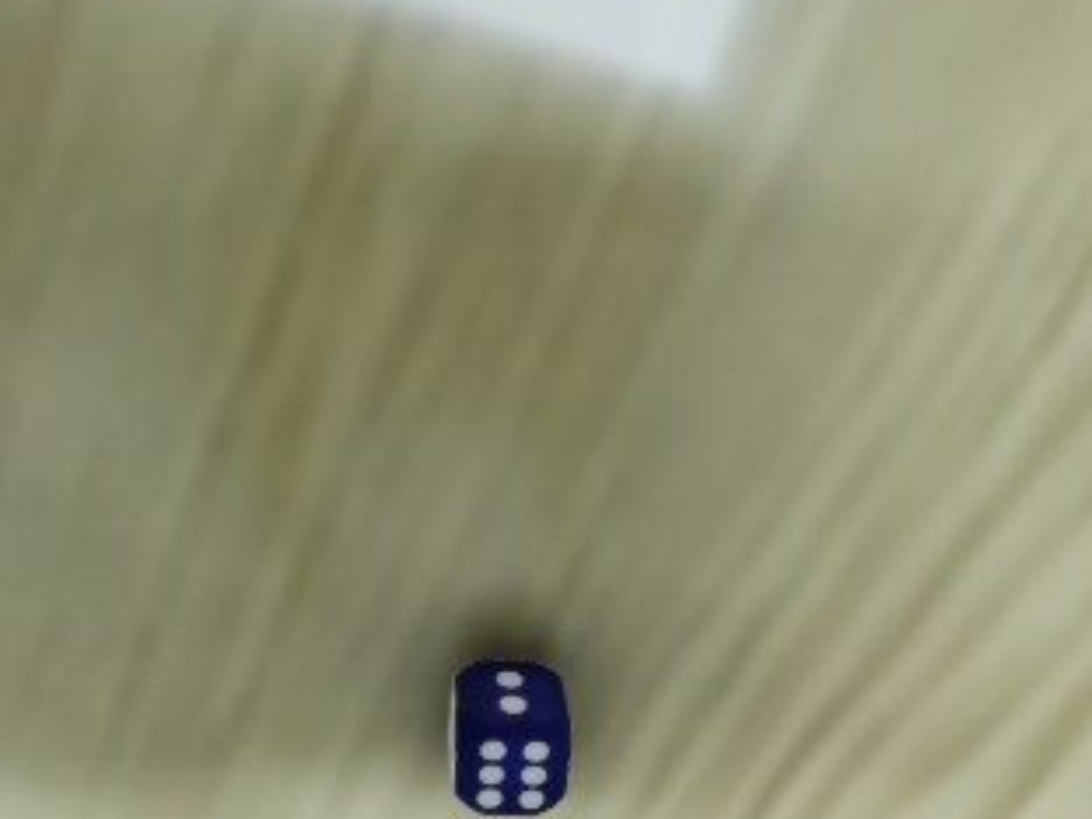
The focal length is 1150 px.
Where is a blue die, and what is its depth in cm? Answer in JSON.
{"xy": [533, 743], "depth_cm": 11.9}
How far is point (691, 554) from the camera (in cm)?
12.4
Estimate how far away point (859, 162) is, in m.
0.11
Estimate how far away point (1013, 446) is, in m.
0.12
